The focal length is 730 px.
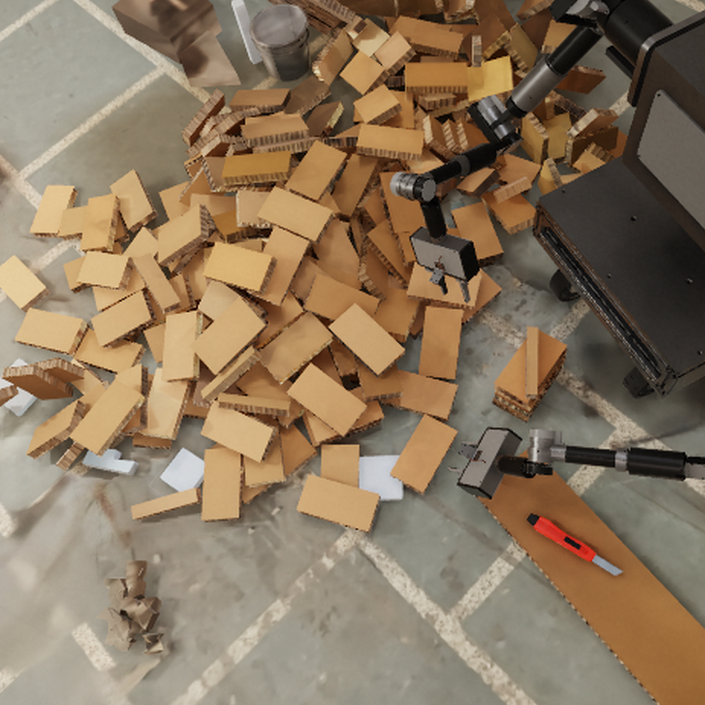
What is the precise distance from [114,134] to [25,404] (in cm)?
97.5

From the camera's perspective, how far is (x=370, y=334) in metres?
1.813

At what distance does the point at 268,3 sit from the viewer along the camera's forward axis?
102.91 inches

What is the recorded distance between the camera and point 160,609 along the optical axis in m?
1.737

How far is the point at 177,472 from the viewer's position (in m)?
1.857

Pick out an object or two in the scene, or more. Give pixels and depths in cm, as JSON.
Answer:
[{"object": "brown cardboard block", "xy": [372, 280], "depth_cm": 188.8}, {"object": "long brown honeycomb cardboard strip", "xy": [623, 599], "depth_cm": 158.2}]

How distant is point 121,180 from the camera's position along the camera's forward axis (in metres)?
2.251

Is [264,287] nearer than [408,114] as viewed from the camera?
Yes

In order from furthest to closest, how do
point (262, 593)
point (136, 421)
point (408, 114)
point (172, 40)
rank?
1. point (172, 40)
2. point (408, 114)
3. point (136, 421)
4. point (262, 593)

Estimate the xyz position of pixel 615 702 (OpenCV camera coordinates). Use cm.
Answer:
(55.5, 73.8, 152.1)

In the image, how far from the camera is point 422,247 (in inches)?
64.95

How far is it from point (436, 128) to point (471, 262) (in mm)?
598

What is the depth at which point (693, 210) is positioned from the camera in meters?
1.328

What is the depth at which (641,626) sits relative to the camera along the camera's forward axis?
155.3 centimetres

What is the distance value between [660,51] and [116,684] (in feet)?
5.642

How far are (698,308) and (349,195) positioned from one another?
972 millimetres

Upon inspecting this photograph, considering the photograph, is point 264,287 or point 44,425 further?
point 44,425

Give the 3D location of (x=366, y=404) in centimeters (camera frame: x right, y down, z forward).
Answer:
(3.4, 13.0, 182.6)
